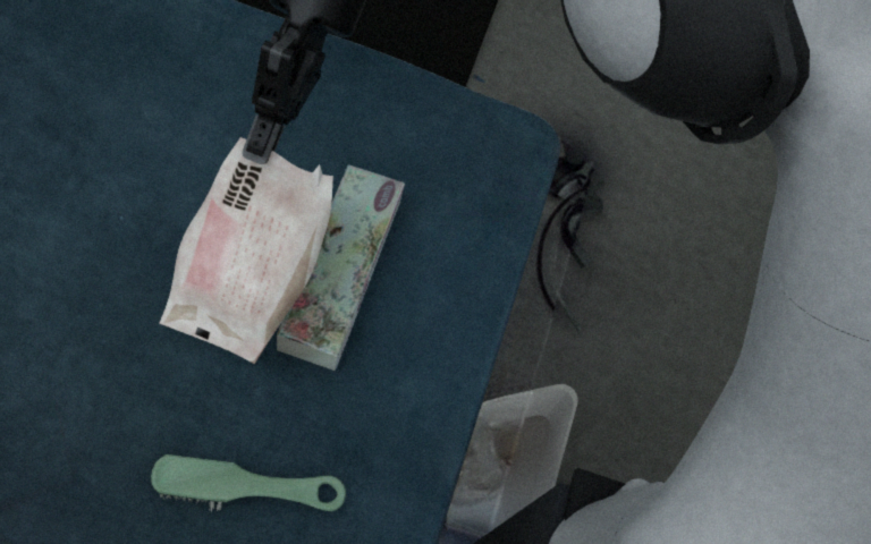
[request] What would a ruler say the white packet @ (x=275, y=251) is, lengthwise?
[A] 9.3 inches
[B] 6.6 inches
[C] 4.7 inches
[D] 13.2 inches
[reply] B
[request] From this photo, how wide is the white packet @ (x=275, y=251)?
[A] 12.1 inches
[B] 2.6 inches
[C] 7.2 inches
[D] 4.3 inches
[reply] D
